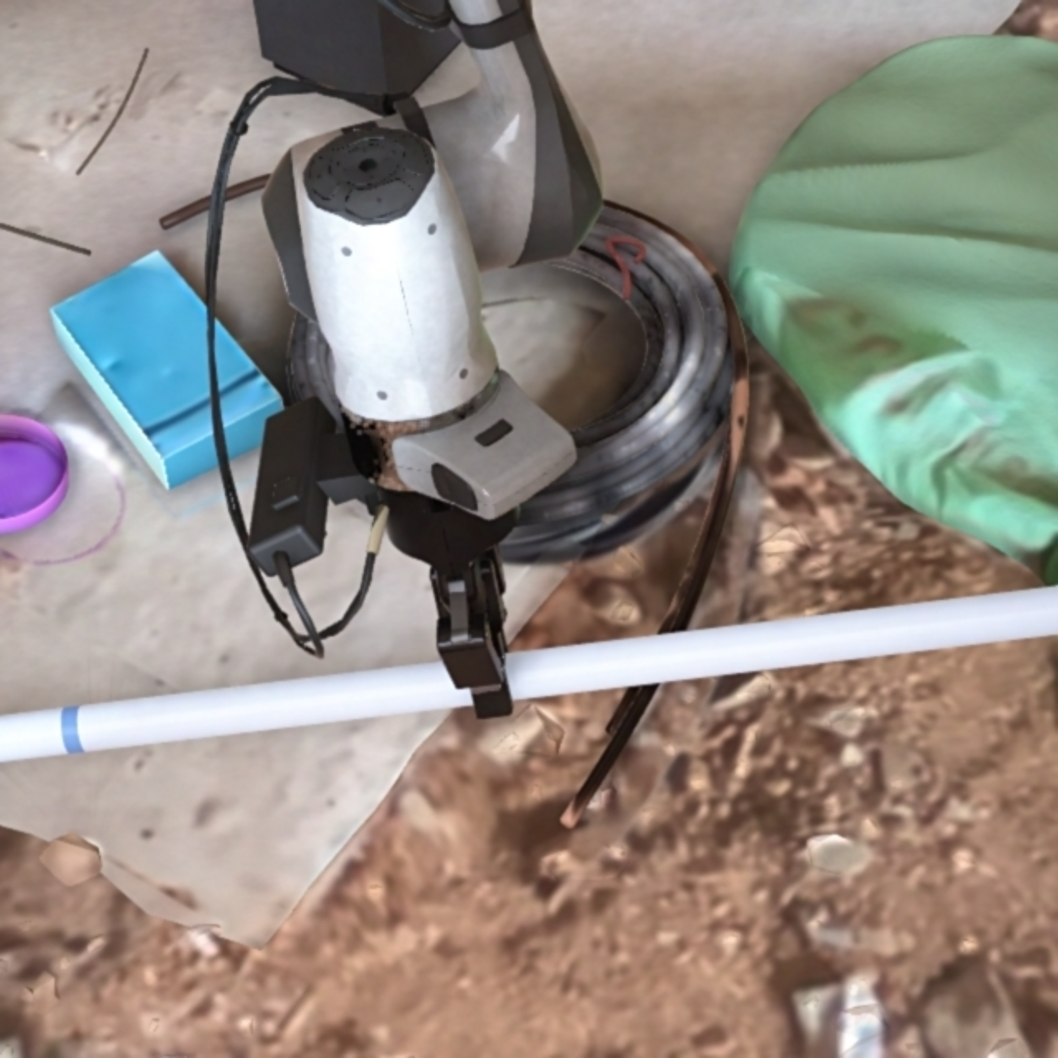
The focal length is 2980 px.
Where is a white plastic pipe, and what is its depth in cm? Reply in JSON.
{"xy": [757, 655], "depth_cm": 167.9}
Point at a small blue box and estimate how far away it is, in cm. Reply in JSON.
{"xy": [121, 334], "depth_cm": 196.9}
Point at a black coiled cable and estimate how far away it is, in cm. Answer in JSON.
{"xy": [617, 460], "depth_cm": 189.9}
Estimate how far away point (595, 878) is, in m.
1.757
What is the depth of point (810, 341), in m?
1.964
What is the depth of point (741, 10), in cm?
217.9
